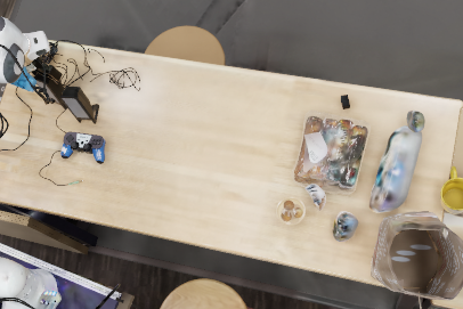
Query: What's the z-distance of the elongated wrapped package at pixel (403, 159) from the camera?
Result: 1.91 m.
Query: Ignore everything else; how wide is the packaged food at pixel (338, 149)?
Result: 0.18 m.
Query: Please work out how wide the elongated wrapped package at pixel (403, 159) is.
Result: 0.10 m.
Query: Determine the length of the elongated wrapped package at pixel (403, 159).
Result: 0.30 m.
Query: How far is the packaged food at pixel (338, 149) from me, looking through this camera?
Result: 1.94 m.
